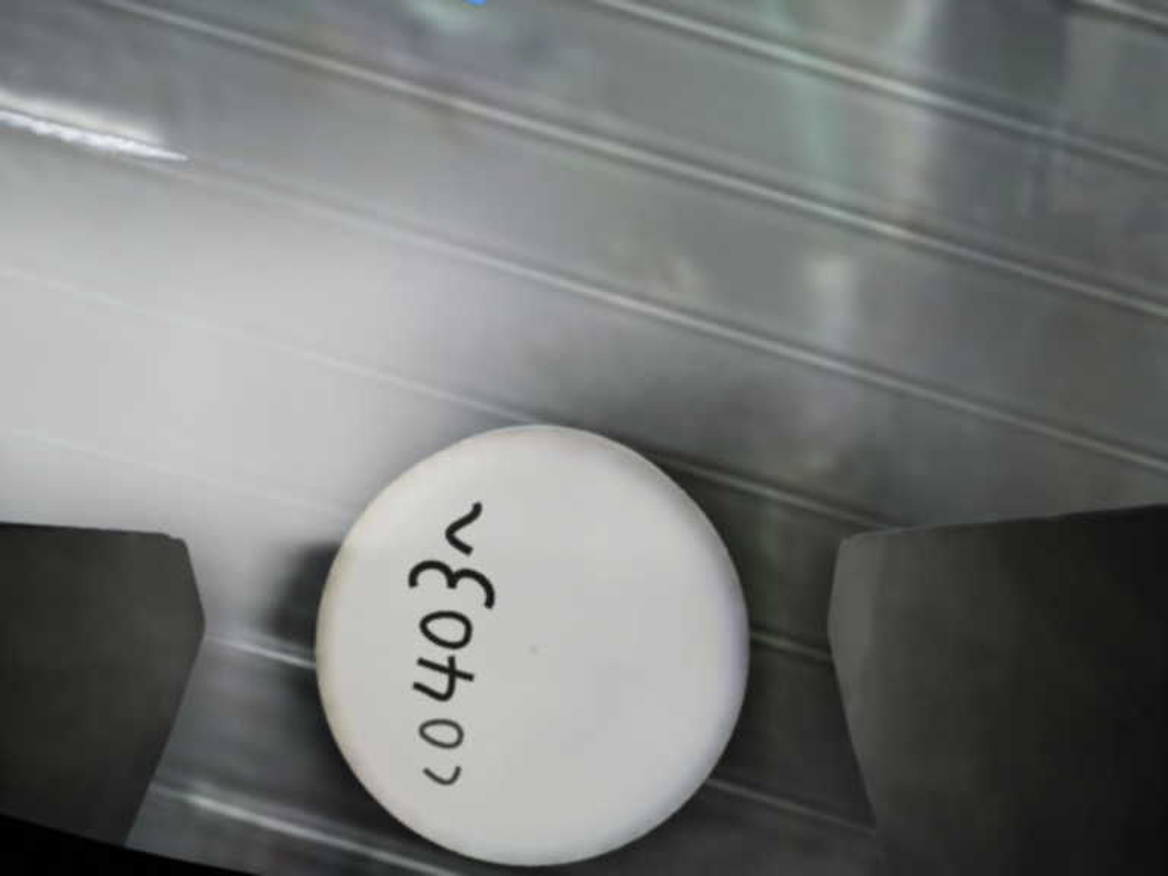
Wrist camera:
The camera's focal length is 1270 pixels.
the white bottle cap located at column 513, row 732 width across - 3.8 cm
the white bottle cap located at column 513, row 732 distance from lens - 11.1 cm
